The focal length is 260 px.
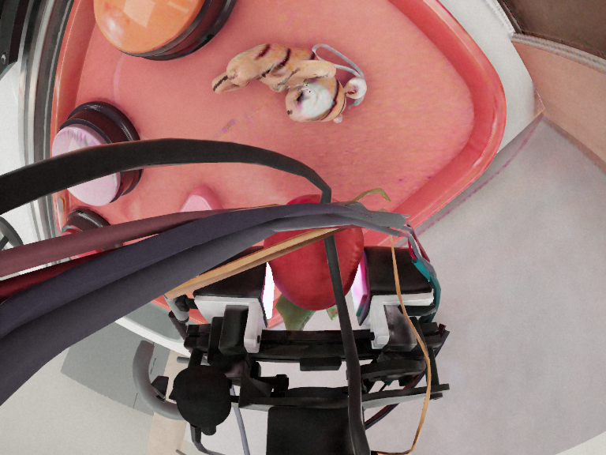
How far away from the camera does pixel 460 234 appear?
0.569 feet

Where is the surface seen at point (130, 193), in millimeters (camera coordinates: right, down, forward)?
(-156, -30, 202)

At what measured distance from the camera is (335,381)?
0.199m

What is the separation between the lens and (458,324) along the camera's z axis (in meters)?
0.140

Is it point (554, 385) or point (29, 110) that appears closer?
point (554, 385)

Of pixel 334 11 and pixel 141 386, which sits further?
pixel 141 386

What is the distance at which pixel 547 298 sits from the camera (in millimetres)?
96

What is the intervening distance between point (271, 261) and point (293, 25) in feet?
0.412

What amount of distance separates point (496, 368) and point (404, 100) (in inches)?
6.53

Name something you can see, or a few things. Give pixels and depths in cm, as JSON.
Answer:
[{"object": "tiger plush", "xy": [286, 62], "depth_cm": 10.7}]

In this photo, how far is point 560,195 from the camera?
4.30 inches

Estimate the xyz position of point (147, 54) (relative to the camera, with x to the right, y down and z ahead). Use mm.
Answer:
(-83, -92, 102)

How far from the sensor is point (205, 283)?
2.3cm

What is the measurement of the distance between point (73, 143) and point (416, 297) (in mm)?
220

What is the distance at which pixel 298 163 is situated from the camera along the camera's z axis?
68 mm

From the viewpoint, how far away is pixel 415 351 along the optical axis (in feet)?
0.265

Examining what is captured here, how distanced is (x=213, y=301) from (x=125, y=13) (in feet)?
0.458

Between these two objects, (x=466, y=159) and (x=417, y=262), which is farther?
(x=466, y=159)
